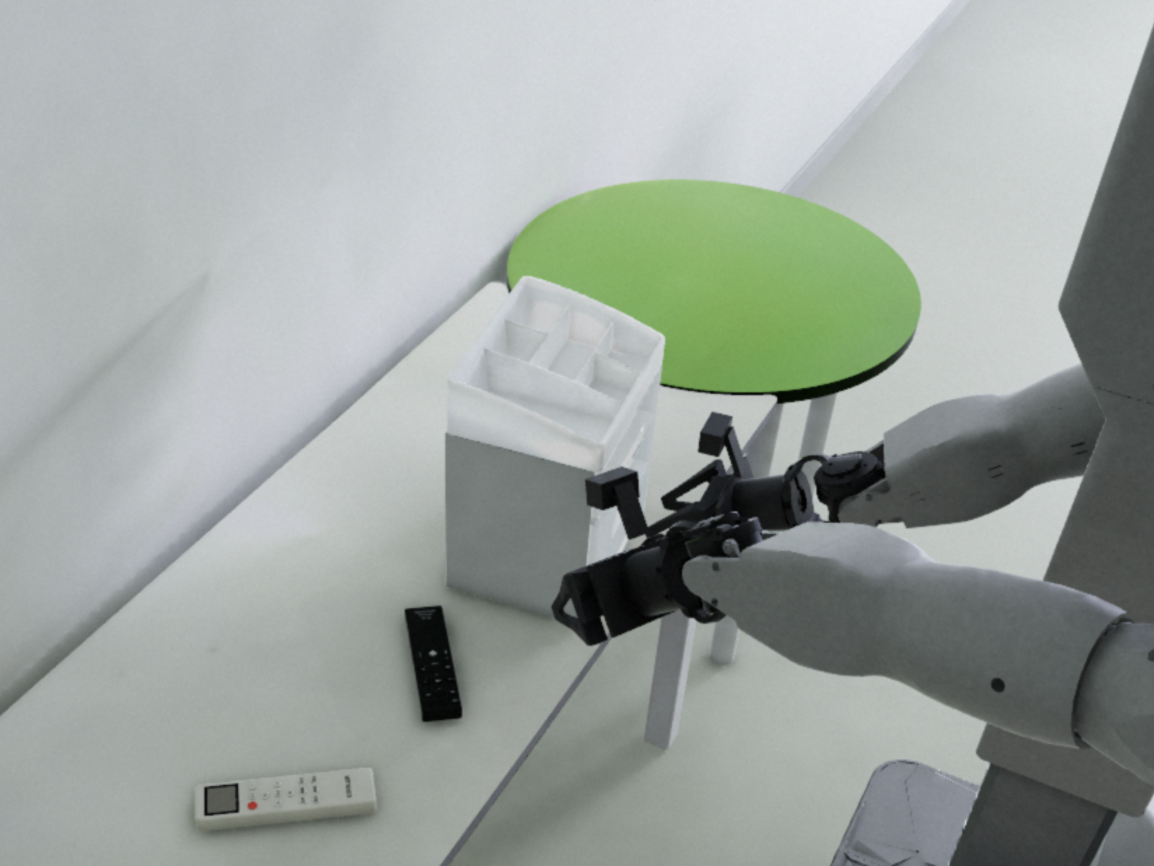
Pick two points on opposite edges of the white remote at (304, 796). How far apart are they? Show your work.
True size: about 16.3 cm
Opposite edges: (194, 808), (374, 789)
Size in pixels = sqrt((374 - 194)^2 + (808 - 789)^2) = 181 px
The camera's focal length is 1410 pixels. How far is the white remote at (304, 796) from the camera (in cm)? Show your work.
Depth = focal length * true size / size in pixels = 1410 * 16.3 / 181 = 127.0 cm
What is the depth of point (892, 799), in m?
1.773
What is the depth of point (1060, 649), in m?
0.905
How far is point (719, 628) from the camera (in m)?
2.220
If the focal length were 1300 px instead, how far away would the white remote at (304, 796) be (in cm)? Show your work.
Depth = focal length * true size / size in pixels = 1300 * 16.3 / 181 = 117.1 cm
